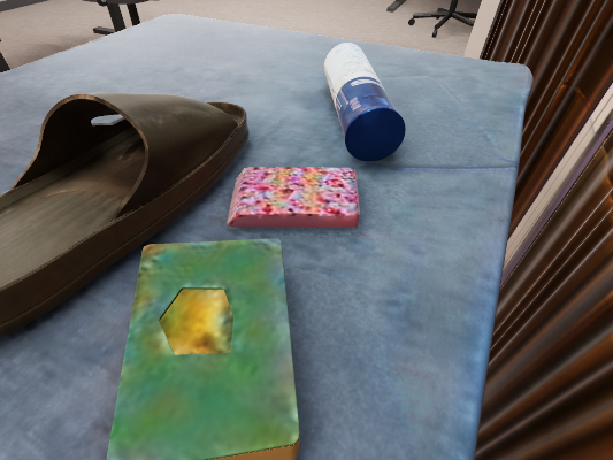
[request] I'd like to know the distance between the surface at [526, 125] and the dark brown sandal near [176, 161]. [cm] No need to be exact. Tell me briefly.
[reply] Going straight from the surface at [526, 125] to the dark brown sandal near [176, 161] covers 70 cm.
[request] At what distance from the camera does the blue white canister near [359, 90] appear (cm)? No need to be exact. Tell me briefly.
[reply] The range from the camera to the blue white canister near [359, 90] is 32 cm.
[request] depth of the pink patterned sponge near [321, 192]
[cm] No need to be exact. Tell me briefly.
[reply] The distance from the camera to the pink patterned sponge near [321, 192] is 27 cm.
